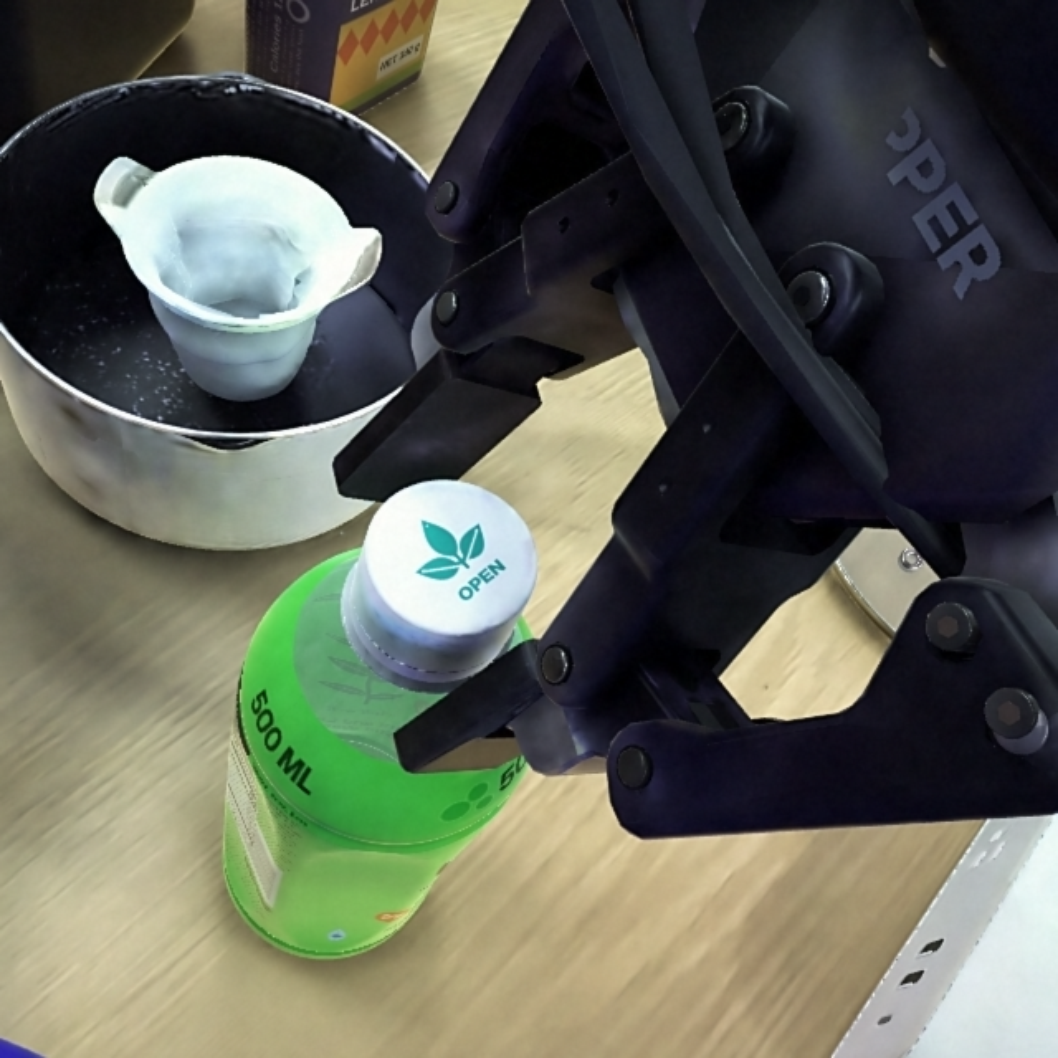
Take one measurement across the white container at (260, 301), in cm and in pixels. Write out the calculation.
Actual span: about 7.2 cm
Opposite edges: (160, 323), (281, 167)
Span in pixels = sqrt((281 - 160)^2 + (323 - 167)^2) = 197 px
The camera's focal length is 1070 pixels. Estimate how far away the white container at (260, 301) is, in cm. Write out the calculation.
Distance = focal length * actual span / span in pixels = 1070 * 7.2 / 197 = 39.1 cm
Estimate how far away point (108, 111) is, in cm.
38.8
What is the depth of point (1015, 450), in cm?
10.4
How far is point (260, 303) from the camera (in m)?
0.41
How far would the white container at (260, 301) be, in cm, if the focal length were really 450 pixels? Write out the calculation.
Distance = focal length * actual span / span in pixels = 450 * 7.2 / 197 = 16.4 cm
